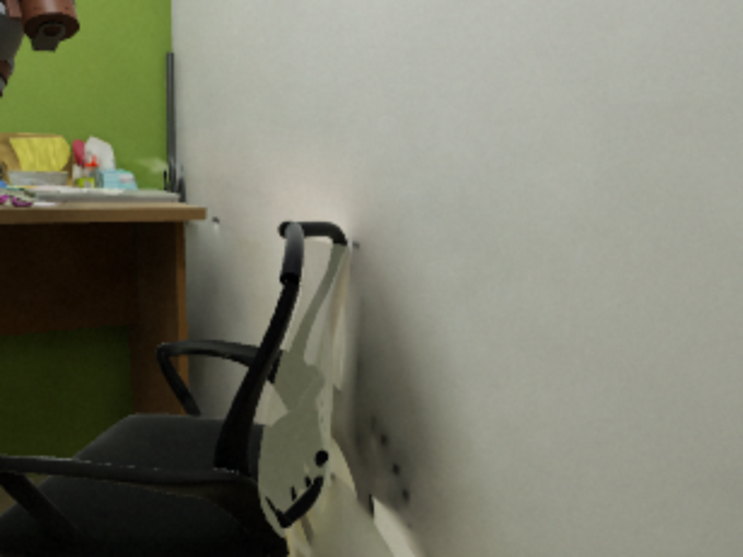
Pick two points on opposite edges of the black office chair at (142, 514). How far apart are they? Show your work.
Physical size ≈ 48.4 cm
Opposite edges: (7, 509), (296, 521)
Apparent size = √((296 - 7)² + (521 - 509)²) = 289 px
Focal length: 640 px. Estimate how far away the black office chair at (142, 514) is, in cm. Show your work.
Depth = focal length × physical size / apparent size = 640 × 48.4 / 289 = 107.2 cm
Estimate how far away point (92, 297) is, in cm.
196.6
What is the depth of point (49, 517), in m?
0.963
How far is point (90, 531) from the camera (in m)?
1.002
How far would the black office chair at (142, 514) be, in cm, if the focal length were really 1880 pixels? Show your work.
Depth = focal length × physical size / apparent size = 1880 × 48.4 / 289 = 314.9 cm
